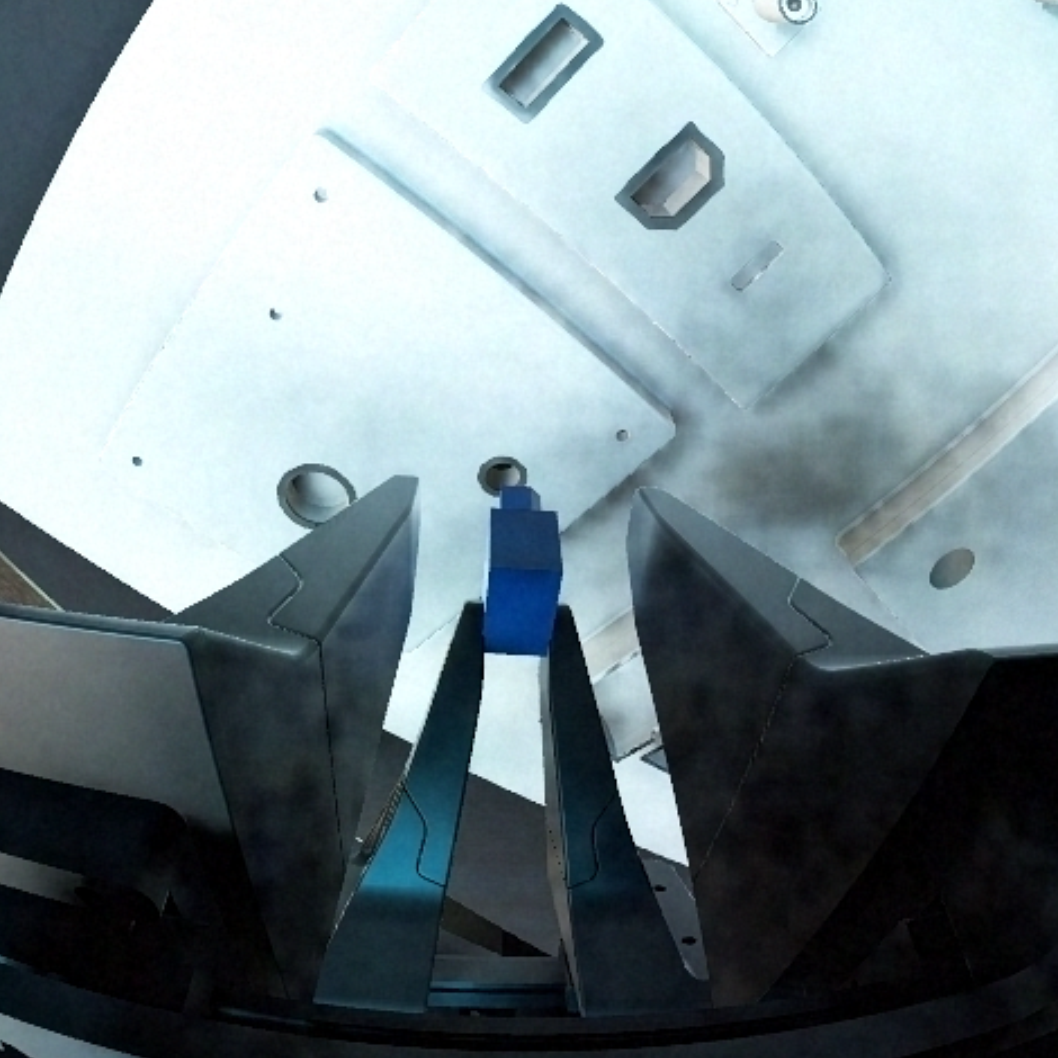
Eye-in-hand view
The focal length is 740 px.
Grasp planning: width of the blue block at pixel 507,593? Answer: 0.5in wide.
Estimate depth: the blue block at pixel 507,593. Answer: About 4.8in from the camera.
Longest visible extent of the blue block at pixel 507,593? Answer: 1.3in.
